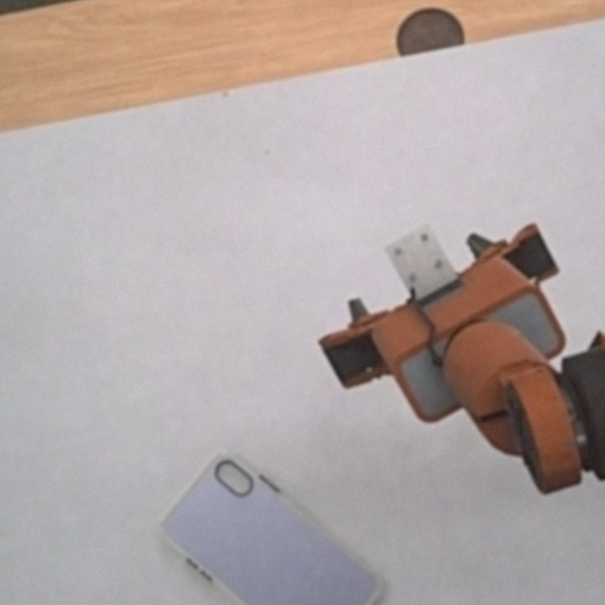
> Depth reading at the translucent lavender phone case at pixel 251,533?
Estimated at 1.11 meters.
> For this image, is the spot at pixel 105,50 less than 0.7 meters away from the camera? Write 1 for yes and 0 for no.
0
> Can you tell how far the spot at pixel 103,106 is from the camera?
It's roughly 1.23 meters from the lens.
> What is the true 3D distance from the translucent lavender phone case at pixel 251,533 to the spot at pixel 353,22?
They're about 0.39 meters apart.
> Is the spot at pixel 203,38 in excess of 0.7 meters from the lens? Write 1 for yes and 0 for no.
1
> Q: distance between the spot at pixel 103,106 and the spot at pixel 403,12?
I'd say 0.24 meters.
